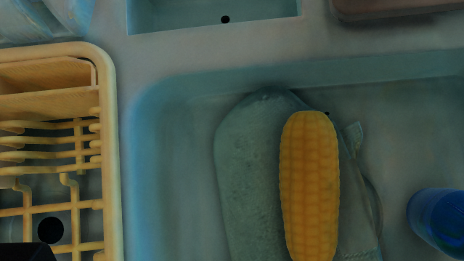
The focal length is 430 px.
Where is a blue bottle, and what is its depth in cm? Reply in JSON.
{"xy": [460, 233], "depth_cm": 18.8}
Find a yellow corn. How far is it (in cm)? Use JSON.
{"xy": [320, 171], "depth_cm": 22.6}
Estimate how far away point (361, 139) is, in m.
0.266
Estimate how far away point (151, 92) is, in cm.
22.9
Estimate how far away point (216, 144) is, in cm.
26.3
